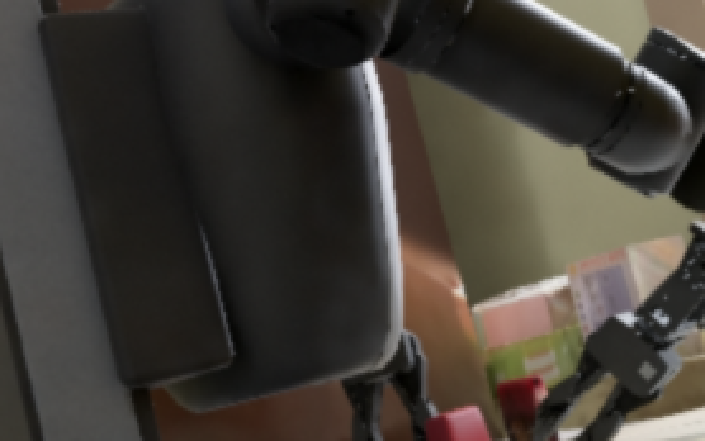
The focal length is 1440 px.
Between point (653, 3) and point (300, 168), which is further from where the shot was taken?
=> point (653, 3)
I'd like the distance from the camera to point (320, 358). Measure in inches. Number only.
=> 42.7
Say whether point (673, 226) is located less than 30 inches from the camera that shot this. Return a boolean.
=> False
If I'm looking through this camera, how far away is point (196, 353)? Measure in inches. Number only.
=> 41.4
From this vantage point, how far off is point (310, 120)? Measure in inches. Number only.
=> 42.1
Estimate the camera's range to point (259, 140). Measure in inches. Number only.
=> 41.6
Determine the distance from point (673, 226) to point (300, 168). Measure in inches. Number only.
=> 42.4
